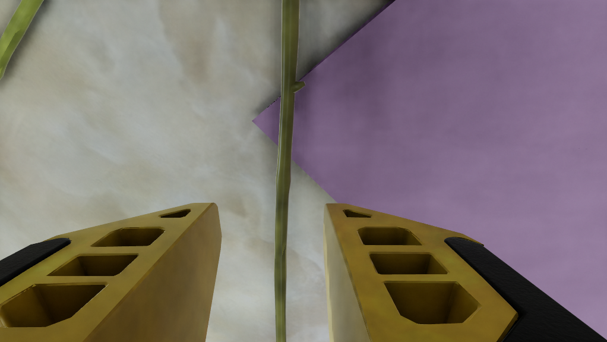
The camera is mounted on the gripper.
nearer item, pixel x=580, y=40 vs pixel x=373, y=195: Pixel x=580, y=40
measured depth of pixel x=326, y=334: 0.190m
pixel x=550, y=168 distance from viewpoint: 0.123m
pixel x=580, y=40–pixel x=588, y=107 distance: 0.022m
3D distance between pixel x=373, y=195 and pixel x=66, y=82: 0.110m
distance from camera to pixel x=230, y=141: 0.133m
